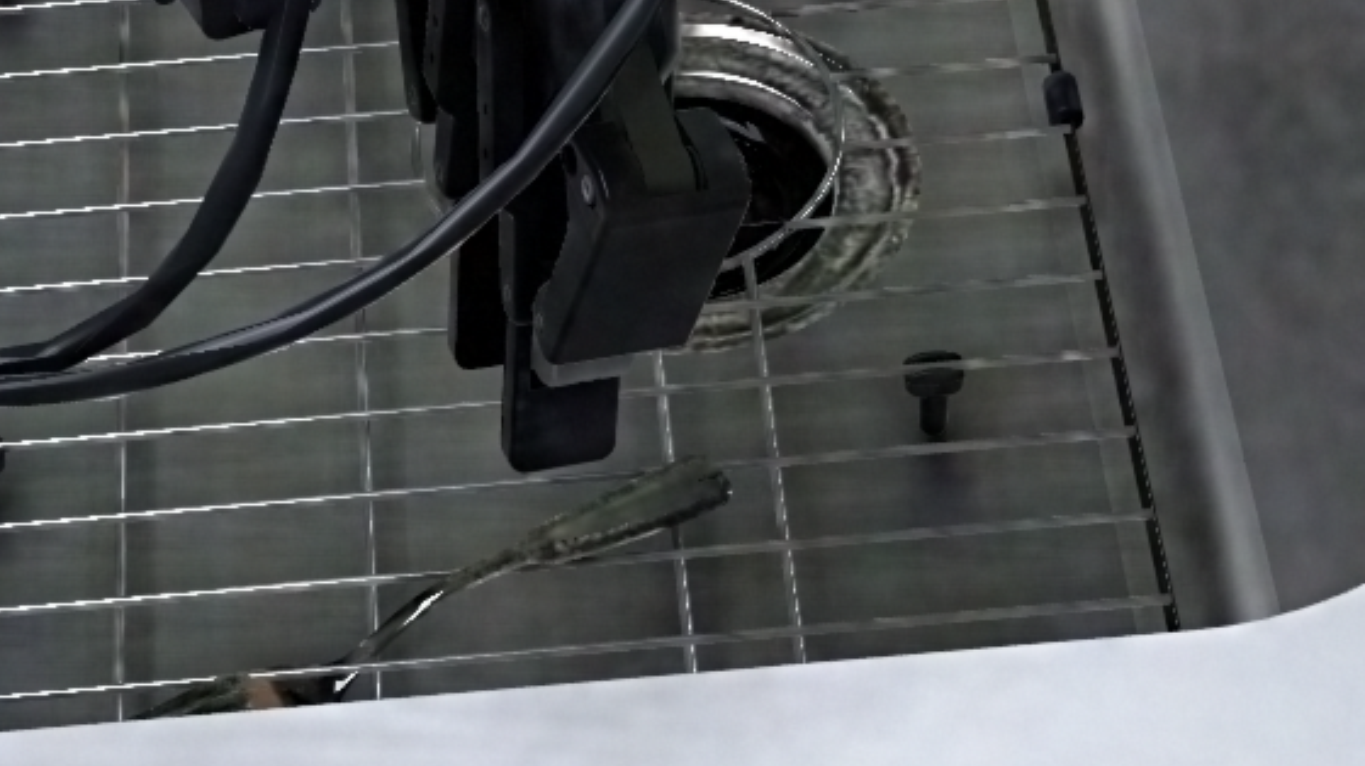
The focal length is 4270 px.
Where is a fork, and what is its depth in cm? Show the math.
Location: (638, 497)
Edges: (387, 621), (722, 472)
Span in the image = sqrt((722 - 387)^2 + (621 - 472)^2) = 367 px
Physical span ≈ 9.2 cm
Depth = focal length * physical span / span in the image = 4270 * 9.2 / 367 = 107.0 cm
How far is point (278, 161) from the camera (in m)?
1.169
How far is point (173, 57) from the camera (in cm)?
119.7
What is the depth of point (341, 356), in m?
1.118
